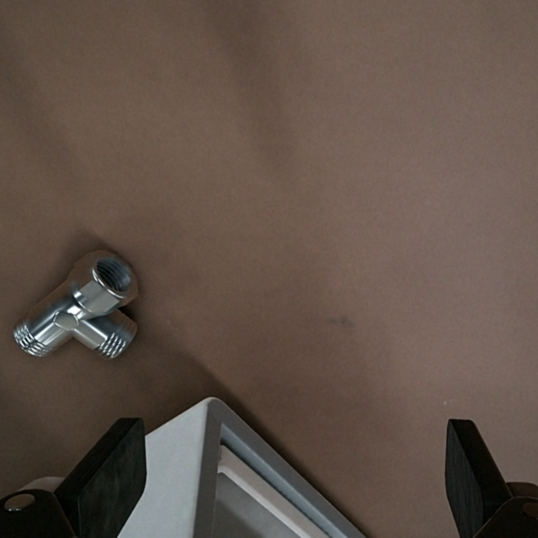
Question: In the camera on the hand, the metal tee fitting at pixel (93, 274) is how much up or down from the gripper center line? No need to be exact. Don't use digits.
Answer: Three centimetres up.

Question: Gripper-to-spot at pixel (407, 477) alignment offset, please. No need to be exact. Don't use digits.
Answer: Five centimetres right; eleven centimetres down.

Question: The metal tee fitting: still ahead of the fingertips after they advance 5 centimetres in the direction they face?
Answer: Yep.

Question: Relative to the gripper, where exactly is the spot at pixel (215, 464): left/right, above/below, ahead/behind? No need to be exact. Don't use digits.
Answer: Four centimetres left; five centimetres down; seven centimetres forward.

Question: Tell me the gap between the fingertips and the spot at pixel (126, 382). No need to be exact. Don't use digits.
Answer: Fifteen centimetres.

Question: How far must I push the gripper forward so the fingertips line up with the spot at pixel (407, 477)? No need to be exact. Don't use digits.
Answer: Fifteen centimetres.

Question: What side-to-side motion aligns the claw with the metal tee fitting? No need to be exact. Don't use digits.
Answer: Nine centimetres left.

